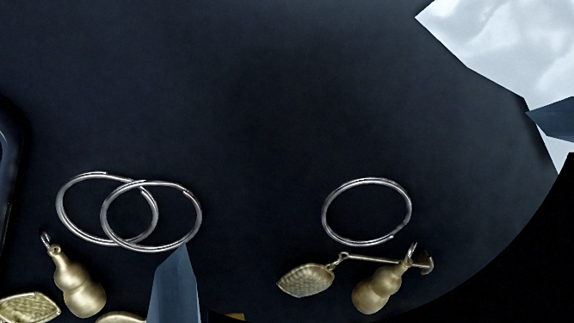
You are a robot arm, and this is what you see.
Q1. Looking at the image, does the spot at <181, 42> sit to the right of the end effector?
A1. No

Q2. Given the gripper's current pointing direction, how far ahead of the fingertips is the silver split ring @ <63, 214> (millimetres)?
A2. 31 mm

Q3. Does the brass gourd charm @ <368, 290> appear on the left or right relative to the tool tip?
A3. Right

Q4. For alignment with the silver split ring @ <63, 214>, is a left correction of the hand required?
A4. Yes

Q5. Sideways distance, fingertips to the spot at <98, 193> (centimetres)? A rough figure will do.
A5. Left 7 cm

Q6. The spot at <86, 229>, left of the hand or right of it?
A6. Left

